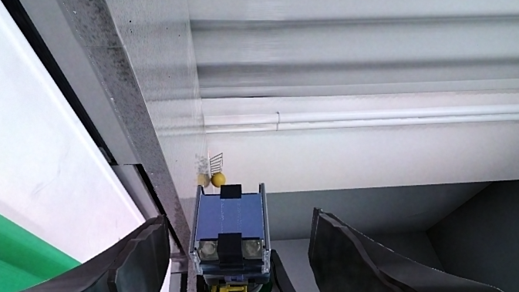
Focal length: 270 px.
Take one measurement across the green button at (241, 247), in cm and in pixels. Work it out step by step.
True size ≈ 2.9 cm
Endpoints: (189, 251), (270, 246)
Apparent size = sqrt((270 - 189)^2 + (251 - 246)^2) = 81 px
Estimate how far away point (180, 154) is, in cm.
56.5
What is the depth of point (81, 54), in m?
0.304
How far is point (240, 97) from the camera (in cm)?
109.6
